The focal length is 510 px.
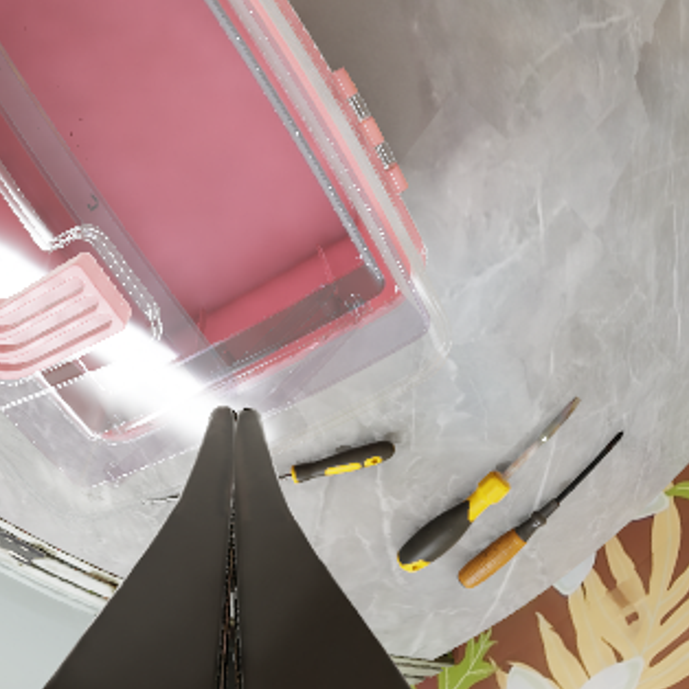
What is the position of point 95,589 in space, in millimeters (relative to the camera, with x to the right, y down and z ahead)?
(-200, 230, 379)

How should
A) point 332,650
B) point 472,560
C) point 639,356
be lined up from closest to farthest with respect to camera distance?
point 332,650 < point 639,356 < point 472,560

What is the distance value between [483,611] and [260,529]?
1.733 feet

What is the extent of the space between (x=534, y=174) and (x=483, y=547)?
31.4 centimetres

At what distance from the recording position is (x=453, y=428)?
32.6cm

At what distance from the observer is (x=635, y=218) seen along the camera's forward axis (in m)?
0.273

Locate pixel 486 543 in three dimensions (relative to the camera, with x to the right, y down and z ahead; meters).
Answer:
(0.127, 0.174, 0.412)

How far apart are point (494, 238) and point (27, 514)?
370mm

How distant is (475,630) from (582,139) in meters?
0.519

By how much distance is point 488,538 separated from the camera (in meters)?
0.409

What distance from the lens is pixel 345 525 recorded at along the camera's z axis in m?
0.361

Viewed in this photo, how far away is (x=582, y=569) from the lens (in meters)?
0.535

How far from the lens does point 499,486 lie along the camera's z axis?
34.4 centimetres

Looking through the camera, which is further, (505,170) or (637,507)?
(637,507)

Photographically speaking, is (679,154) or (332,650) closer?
(332,650)

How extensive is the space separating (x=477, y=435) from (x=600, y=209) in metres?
0.161

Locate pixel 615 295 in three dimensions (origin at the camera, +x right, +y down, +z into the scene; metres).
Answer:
(0.177, -0.022, 0.299)

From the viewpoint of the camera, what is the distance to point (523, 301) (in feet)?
0.934

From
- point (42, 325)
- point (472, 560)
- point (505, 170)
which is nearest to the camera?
point (42, 325)

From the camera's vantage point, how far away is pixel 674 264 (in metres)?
0.300

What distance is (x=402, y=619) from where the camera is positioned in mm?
467

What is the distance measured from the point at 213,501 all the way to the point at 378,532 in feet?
1.066

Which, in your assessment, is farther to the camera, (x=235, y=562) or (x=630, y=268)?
(x=630, y=268)
